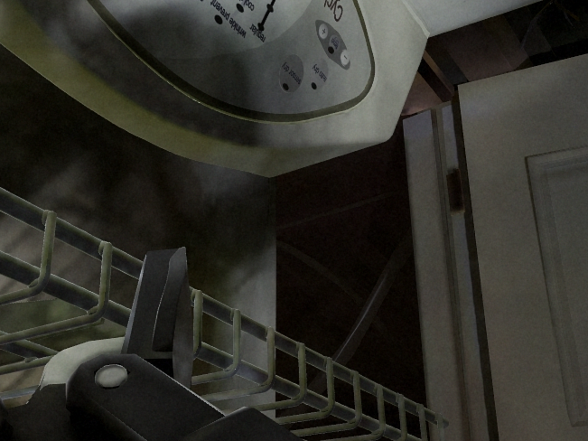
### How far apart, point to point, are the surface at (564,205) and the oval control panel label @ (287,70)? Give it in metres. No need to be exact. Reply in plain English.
The segment joining the surface at (564,205) and the oval control panel label @ (287,70) has a length of 1.33 meters.

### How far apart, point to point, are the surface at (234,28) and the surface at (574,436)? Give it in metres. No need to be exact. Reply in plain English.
The segment joining the surface at (234,28) and the surface at (574,436) has a length of 1.29 meters.

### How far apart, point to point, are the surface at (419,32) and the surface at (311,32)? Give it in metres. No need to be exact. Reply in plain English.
The segment joining the surface at (419,32) and the surface at (311,32) has a length of 0.13 meters.

